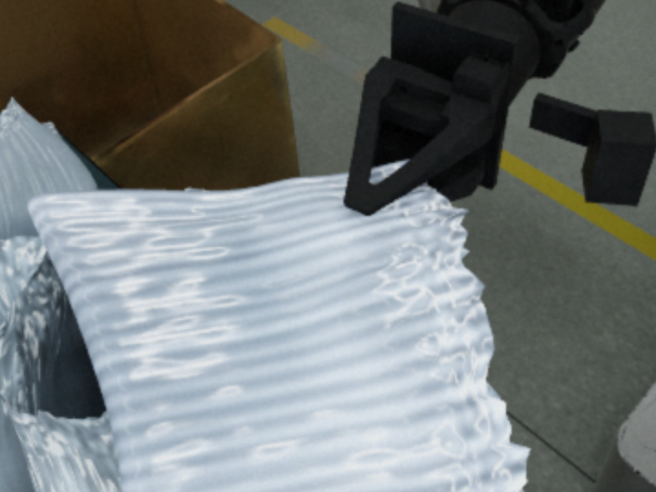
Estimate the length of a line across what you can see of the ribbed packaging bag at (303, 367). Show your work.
Physical span ≈ 15.6 cm
Opposite edges: (102, 393), (493, 343)
Apparent span = sqrt((493 - 102)^2 + (393 - 343)^2) = 394 px
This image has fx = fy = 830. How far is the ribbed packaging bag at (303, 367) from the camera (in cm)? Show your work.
Depth = focal length * physical span / apparent span = 830 * 15.6 / 394 = 32.9 cm
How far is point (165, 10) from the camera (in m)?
1.461
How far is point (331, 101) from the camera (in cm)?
217.8
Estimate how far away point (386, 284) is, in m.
0.352
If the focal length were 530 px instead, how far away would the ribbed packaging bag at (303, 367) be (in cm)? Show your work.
Depth = focal length * physical span / apparent span = 530 * 15.6 / 394 = 21.0 cm
